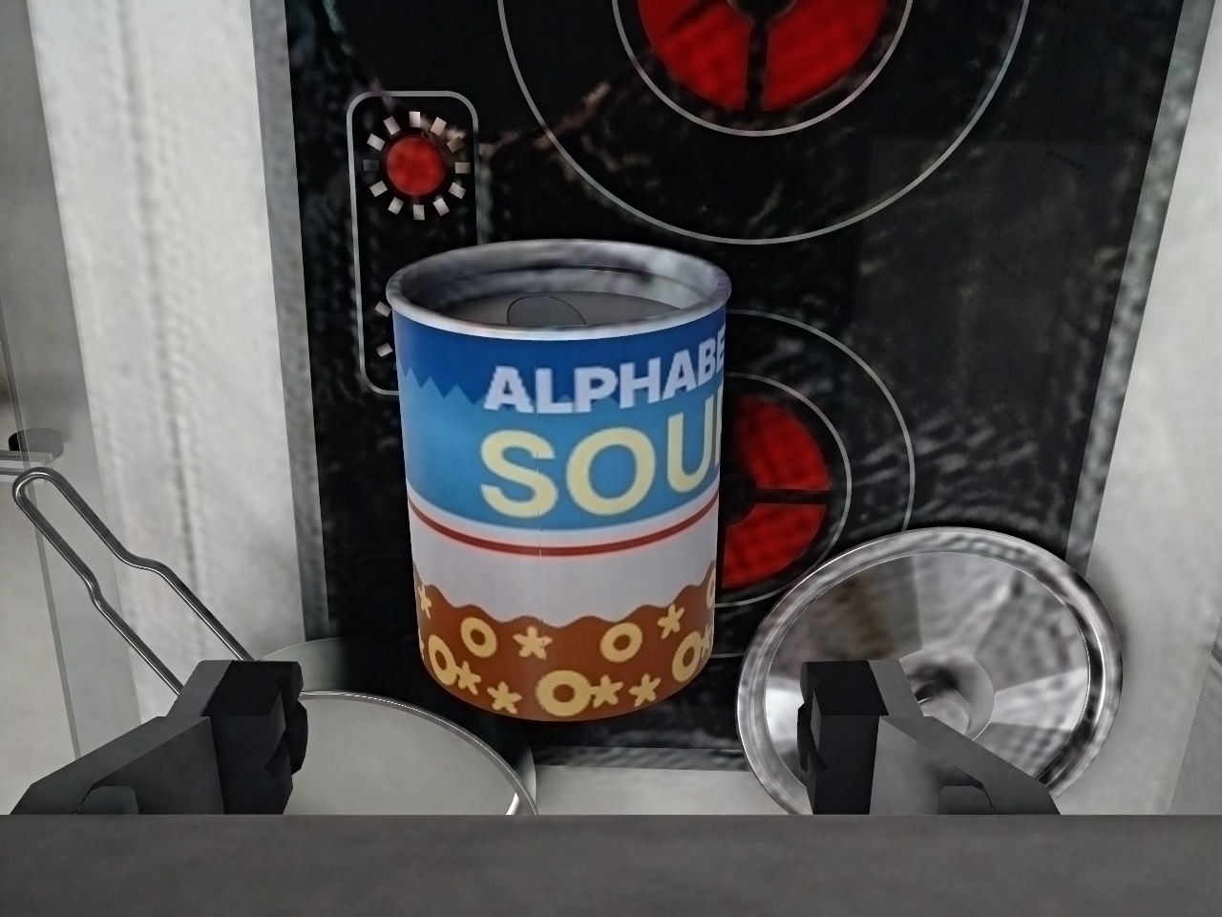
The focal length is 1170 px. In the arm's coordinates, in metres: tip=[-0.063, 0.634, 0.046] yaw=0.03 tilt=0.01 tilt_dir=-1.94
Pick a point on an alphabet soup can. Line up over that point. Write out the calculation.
Alphabet soup can: pixel (604, 586)
Spot straight below the gripper: (561, 590)
Gap right in the image ~ 0.008 m
Gap up in the image ~ 0.000 m
Image right, in the arm's axes = (cos(yaw), sin(yaw)) = (cos(0.03), sin(0.03)) = (1.000, 0.030)
Image up, in the arm's axes = (-sin(yaw), cos(yaw)) = (-0.030, 1.000)
Move = gap right * image right + gap up * image up = 0.008 * (1.000, 0.030) + 0.000 * (-0.030, 1.000) = (0.008, 0.000) m
Goal = tip + move = (-0.063, 0.634) + (0.008, 0.000) = (-0.055, 0.634) m
Distance to move = sqrt(0.008**2 + 0.000**2) = 0.008 m
Lined up already (within 0.02 m)? 0.008 < 0.02, so yes
